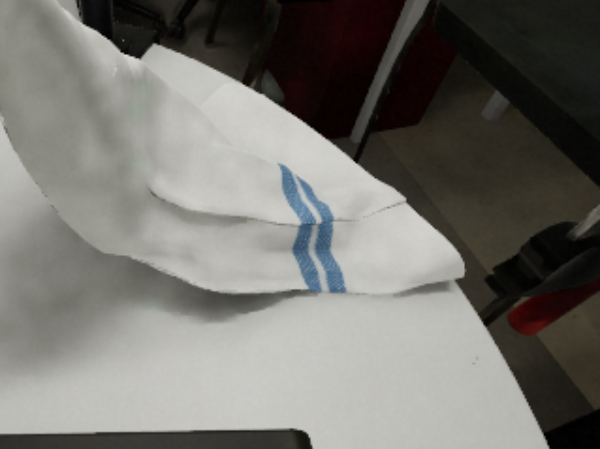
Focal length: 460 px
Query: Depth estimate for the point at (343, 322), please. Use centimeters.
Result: 28.3 centimeters
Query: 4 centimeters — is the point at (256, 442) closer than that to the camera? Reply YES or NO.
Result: NO
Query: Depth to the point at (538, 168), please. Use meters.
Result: 1.684 meters
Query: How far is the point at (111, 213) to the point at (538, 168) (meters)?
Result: 1.652 meters
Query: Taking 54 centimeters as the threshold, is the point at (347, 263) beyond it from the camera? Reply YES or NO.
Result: NO
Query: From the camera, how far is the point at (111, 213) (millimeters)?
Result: 206 millimeters
